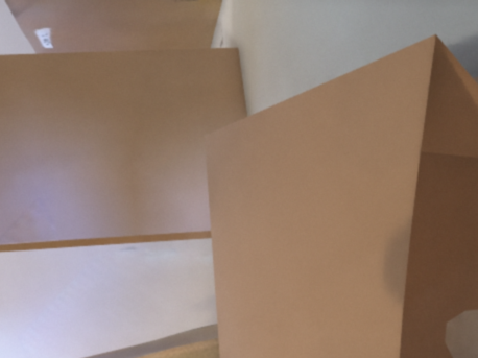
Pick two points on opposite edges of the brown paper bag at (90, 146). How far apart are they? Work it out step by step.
Actual size ≈ 21.5 cm
Opposite edges: (88, 52), (94, 245)
Apparent size = √((94 − 88)² + (245 − 52)²) = 193 px
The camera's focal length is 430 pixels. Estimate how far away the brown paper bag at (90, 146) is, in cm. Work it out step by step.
Depth = focal length × actual size ÷ apparent size = 430 × 21.5 ÷ 193 = 47.9 cm
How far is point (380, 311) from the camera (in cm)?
11.2
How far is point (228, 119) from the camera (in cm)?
48.1
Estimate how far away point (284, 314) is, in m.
0.186
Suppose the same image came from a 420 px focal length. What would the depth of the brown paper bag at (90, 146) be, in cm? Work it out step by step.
Depth = focal length × actual size ÷ apparent size = 420 × 21.5 ÷ 193 = 46.8 cm
